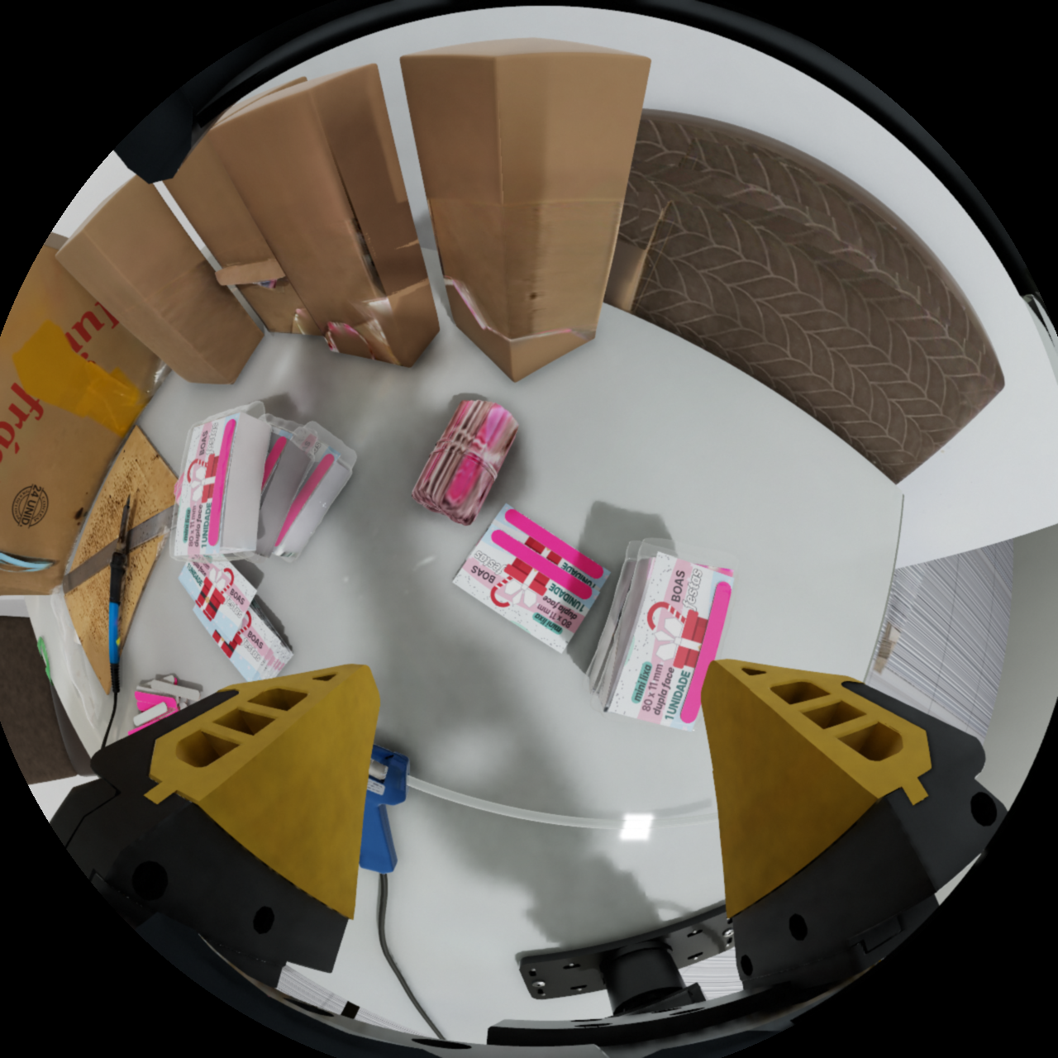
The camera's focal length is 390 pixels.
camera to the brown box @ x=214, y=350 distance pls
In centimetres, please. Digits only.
26.4
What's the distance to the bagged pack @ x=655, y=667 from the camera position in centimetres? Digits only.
18.3
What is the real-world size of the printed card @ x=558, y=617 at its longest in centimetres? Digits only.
8.9
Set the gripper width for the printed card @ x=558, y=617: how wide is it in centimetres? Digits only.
4.9
